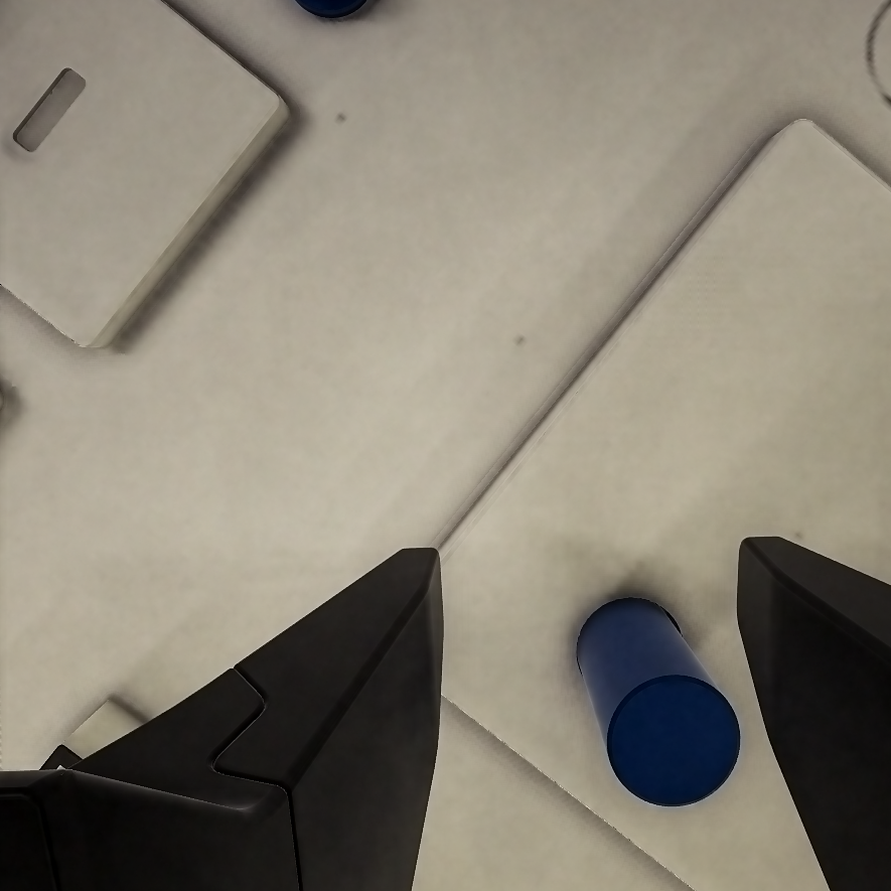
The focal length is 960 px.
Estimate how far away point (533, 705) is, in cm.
15.1
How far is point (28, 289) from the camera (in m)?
0.15
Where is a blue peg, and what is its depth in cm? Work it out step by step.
Location: (664, 718)
Edge pixels: (602, 736), (704, 668)
Apparent size = √((704 - 602)² + (736 - 668)²) = 123 px
True size ≈ 1.6 cm
Distance = focal length × true size / apparent size = 960 × 1.6 / 123 = 12.5 cm
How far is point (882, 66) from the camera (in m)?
0.16
